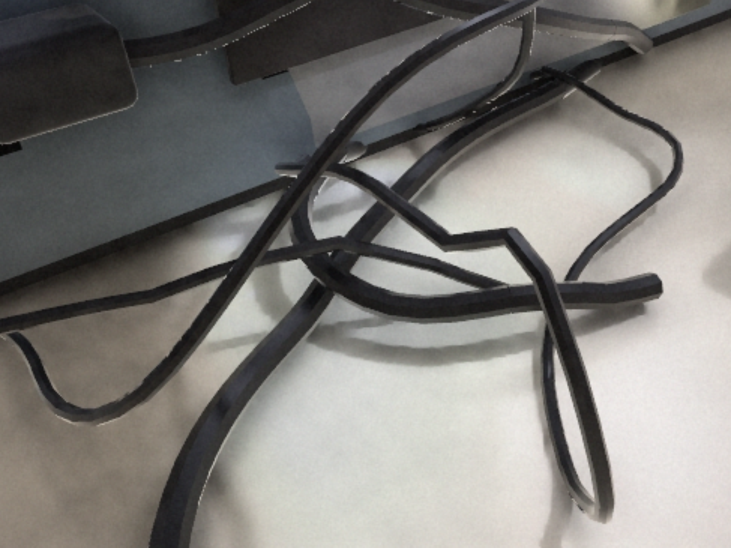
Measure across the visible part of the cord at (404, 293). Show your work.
Physical size ≈ 5.3 cm
Edges: (318, 281), (532, 311)
Size in pixels = √((532 - 318)² + (311 - 281)²) = 216 px
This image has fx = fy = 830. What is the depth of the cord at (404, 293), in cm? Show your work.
Distance = focal length · physical size / size in pixels = 830 · 5.3 / 216 = 20.4 cm
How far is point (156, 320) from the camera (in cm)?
22.6
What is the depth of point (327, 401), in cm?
19.2
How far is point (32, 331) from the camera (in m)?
0.229
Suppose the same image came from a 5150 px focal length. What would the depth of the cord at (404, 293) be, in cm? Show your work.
Distance = focal length · physical size / size in pixels = 5150 · 5.3 / 216 = 126.4 cm
